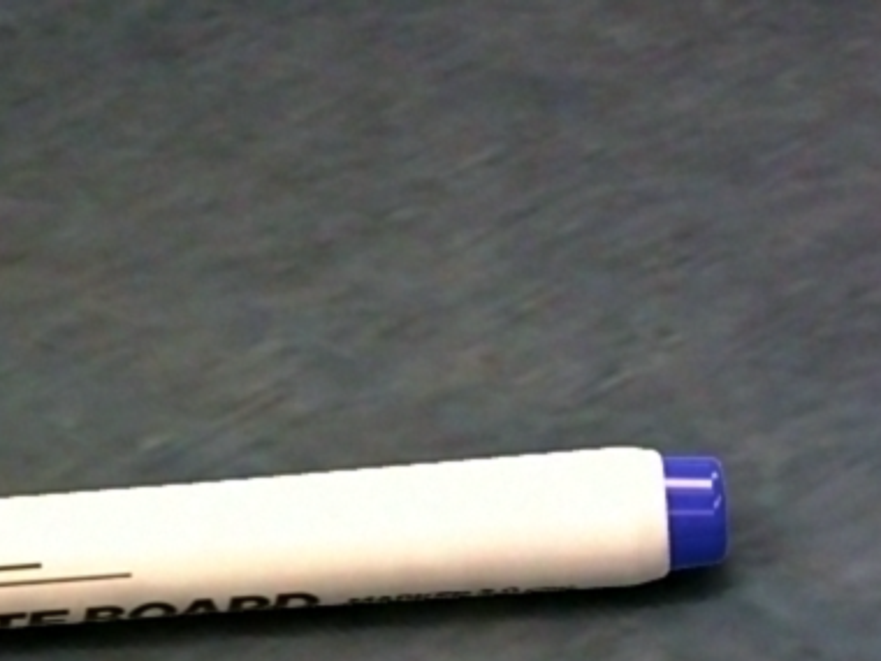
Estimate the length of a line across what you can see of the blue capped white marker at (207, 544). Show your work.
Real size: about 1.4 cm
Endpoints: (203, 484), (213, 612)
Size in pixels = sqrt((213 - 203)^2 + (612 - 484)^2) = 128 px
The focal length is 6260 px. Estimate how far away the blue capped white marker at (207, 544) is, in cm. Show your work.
Depth = focal length * real size / size in pixels = 6260 * 1.4 / 128 = 68.5 cm
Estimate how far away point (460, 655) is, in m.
0.704
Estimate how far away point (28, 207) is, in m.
0.804
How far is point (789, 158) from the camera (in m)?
0.796
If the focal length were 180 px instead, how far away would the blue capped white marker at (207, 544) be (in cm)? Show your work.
Depth = focal length * real size / size in pixels = 180 * 1.4 / 128 = 2.0 cm
